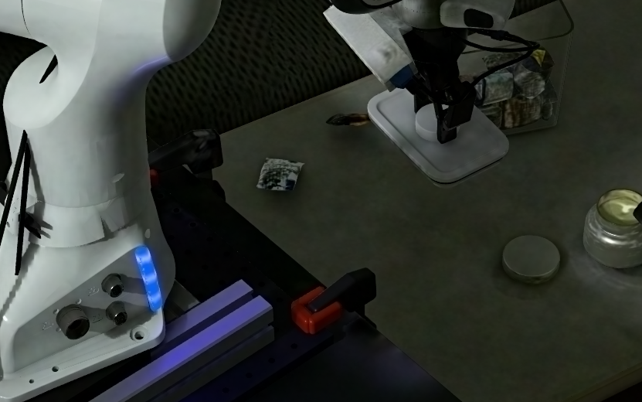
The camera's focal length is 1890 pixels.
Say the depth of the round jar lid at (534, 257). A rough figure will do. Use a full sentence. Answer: The camera is separated from the round jar lid at (534, 257) by 2.1 m.
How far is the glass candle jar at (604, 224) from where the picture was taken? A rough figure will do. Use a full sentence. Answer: The estimated depth of the glass candle jar at (604, 224) from the camera is 2.1 m.
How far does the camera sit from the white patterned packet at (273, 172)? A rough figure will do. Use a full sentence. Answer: The distance from the camera to the white patterned packet at (273, 172) is 2.2 m.
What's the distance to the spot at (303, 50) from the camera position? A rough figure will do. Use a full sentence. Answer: From where the picture was taken, the spot at (303, 50) is about 2.5 m away.
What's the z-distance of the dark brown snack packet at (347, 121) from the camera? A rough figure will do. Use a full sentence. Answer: From the lens, the dark brown snack packet at (347, 121) is about 2.2 m away.
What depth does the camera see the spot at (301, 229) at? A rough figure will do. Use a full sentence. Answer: The distance from the camera to the spot at (301, 229) is 2.2 m.
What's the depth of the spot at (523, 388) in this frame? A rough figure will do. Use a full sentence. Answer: In this image, the depth of the spot at (523, 388) is roughly 2.0 m.
